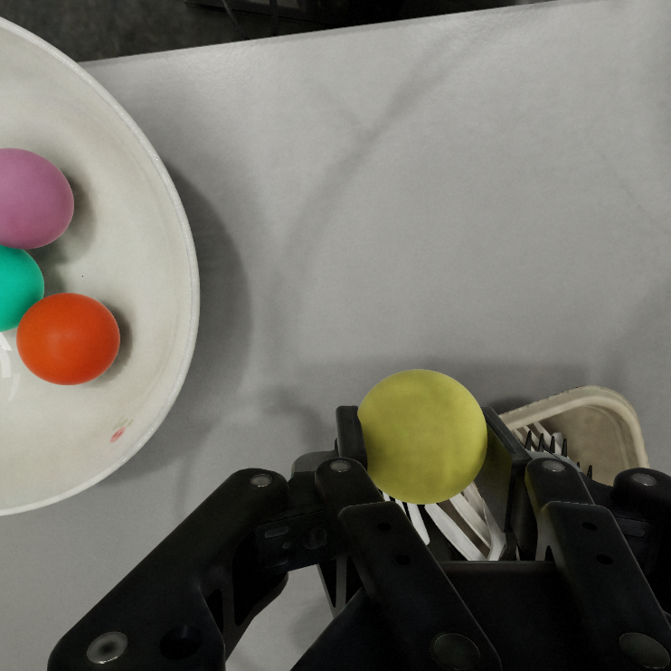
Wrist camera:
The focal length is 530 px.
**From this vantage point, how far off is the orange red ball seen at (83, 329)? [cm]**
It's roughly 21.3 centimeters from the lens.

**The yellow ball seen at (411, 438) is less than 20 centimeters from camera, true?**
yes

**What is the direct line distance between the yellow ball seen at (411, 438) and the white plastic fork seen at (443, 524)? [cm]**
approx 16.1 centimeters

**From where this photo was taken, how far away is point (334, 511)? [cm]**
Close to 10.8 centimeters.

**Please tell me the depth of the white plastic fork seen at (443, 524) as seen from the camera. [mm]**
281 millimeters, roughly.

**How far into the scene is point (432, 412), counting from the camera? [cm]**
Its depth is about 14.3 centimeters.

